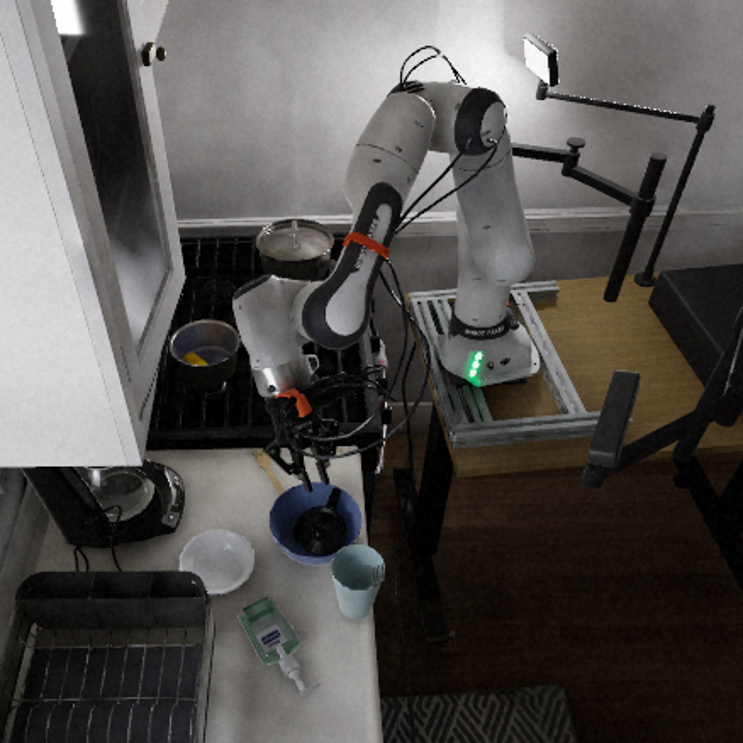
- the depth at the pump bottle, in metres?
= 1.27
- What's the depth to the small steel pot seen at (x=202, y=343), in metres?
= 1.76
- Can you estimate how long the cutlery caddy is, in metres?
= 0.30
